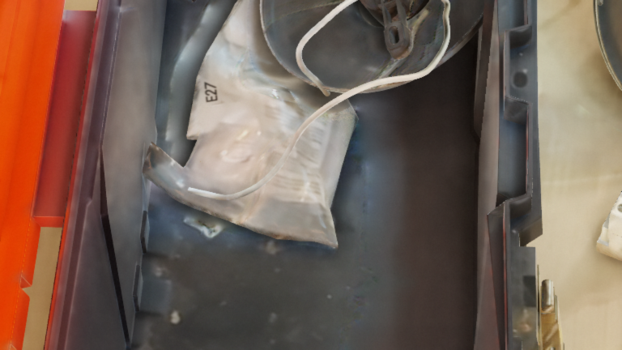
Say which is more distant from the camera: pixel (206, 46) or pixel (60, 44).
My answer is pixel (206, 46).

how far apart the black light fitting seen at (372, 52) and pixel (142, 82)
Approximately 122 millimeters.

What depth does the camera see the black light fitting seen at (372, 52) at?
Maybe 1130 millimeters.

Say the depth of pixel (142, 82).
It's 1101 millimeters away.

